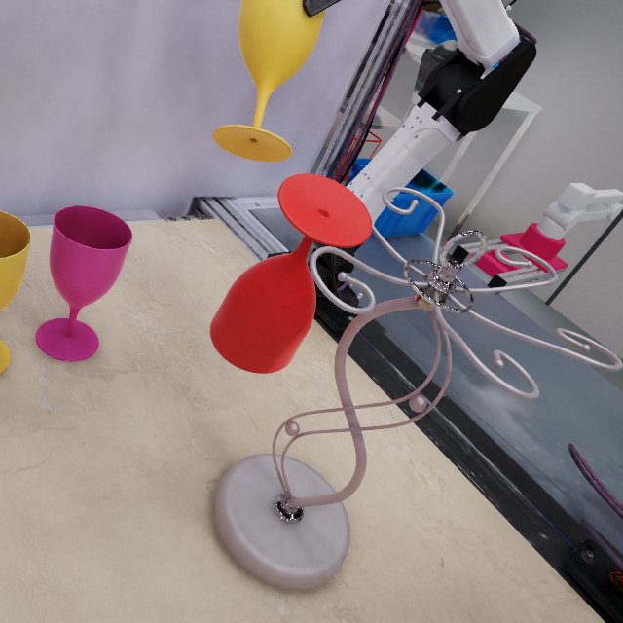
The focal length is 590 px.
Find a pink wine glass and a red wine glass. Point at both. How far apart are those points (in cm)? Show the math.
Pink wine glass: pixel (97, 259), depth ≈ 60.7 cm
Red wine glass: pixel (270, 340), depth ≈ 49.6 cm
Offset across the image ≈ 18.8 cm
Depth offset = 60.7 − 49.6 = 11.1 cm
Straight-line distance = √(offset across the image² + depth offset²) = √(18.8² + 11.1²) = 21.8 cm
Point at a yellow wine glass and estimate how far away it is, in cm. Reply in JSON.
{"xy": [262, 31], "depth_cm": 52.8}
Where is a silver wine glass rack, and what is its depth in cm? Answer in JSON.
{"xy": [270, 542], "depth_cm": 57.2}
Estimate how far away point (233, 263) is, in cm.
98.6
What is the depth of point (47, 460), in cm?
58.6
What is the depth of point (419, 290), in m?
0.417
